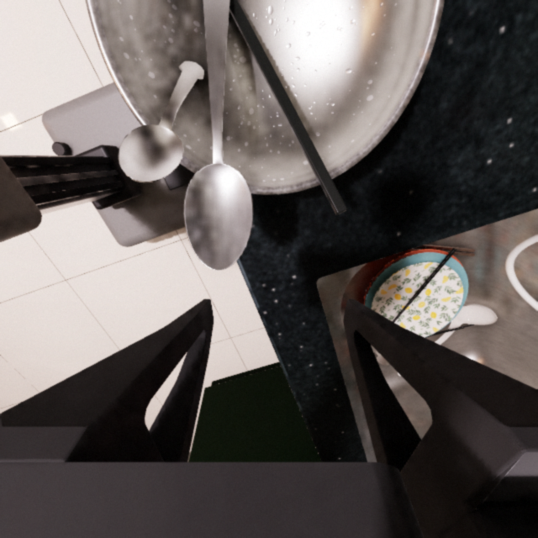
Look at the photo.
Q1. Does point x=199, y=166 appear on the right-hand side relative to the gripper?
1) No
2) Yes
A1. 1

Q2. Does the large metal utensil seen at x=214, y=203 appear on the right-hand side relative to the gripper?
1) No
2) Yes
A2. 1

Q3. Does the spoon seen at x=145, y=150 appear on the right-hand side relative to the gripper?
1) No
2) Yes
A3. 1

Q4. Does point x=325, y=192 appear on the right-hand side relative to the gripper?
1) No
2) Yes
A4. 2

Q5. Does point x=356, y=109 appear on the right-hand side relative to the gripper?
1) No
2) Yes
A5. 2

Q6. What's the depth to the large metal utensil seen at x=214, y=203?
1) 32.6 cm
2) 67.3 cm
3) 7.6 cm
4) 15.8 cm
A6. 4

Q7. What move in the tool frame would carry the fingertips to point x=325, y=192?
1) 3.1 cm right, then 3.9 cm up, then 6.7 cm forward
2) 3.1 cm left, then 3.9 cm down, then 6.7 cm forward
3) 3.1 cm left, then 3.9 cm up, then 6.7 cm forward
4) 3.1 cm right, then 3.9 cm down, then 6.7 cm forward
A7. 1

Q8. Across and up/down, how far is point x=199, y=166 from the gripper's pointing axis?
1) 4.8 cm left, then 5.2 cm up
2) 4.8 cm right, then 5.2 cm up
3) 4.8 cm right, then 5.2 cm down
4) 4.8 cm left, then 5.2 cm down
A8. 1

